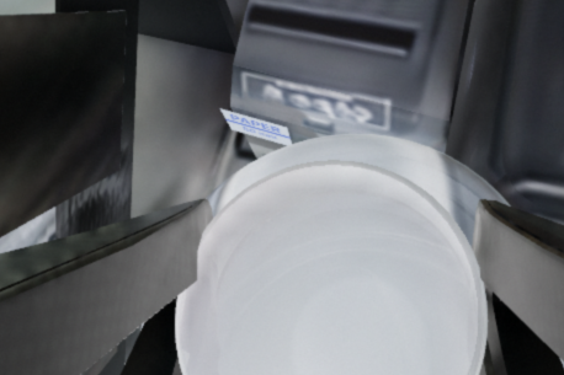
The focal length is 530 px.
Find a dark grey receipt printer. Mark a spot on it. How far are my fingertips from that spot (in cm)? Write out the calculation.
Where the fingertips would meet: pixel (339, 241), depth ≈ 7.9 cm
Dark grey receipt printer: pixel (386, 5), depth ≈ 27.5 cm
Forward = object depth − fingertip depth = 27.5 − 7.9 = 19.6 cm
Right of the fingertips ≈ 2.0 cm
Down from the fingertips ≈ -8.2 cm
Distance = √(forward² + right² + down²) = √(19.6² + 2.0² + (-8.2)²) = 21.3 cm
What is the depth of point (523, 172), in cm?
19.9
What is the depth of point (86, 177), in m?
0.213
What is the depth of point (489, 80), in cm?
24.1
